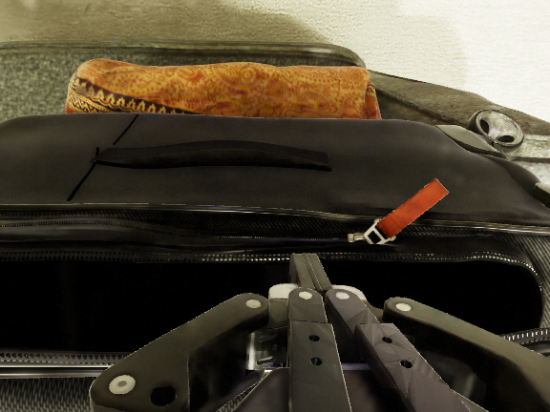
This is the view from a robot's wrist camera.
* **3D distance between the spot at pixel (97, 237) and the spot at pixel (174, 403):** 120 mm
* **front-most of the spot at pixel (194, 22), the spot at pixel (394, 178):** The spot at pixel (394, 178)
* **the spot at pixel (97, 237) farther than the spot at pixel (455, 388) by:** 61 mm
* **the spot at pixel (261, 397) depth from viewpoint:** 82 mm
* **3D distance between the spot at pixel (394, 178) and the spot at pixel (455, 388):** 171 mm
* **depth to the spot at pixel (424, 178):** 267 mm
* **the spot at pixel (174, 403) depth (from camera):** 75 mm
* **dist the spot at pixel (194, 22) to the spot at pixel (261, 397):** 940 mm
